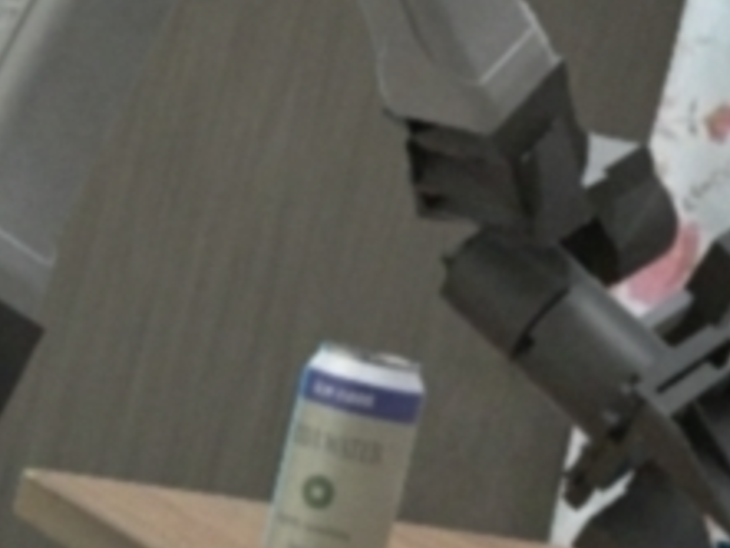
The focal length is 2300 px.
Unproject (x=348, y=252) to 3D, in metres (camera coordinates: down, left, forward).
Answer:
(-0.026, 0.020, 2.828)

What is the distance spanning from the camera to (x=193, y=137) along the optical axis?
2.698m

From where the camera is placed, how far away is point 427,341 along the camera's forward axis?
114.42 inches

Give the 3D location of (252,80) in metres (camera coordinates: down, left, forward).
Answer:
(-0.229, 0.133, 2.727)

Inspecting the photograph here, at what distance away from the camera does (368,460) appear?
1.213 metres

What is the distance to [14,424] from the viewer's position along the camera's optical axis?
2635 mm

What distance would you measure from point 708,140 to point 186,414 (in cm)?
102.1

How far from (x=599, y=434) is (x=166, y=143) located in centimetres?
171.0

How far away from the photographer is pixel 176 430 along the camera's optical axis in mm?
2742

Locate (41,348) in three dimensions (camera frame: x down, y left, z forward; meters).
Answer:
(0.085, 0.369, 2.638)

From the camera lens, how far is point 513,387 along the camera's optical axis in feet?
9.792

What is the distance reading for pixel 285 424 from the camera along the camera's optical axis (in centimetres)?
281.8

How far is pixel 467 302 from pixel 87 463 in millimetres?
1669

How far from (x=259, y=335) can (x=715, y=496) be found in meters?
1.813

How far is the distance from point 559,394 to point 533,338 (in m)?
0.029

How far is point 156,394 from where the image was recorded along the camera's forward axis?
8.930 ft

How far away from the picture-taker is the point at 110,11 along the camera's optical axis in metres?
0.844
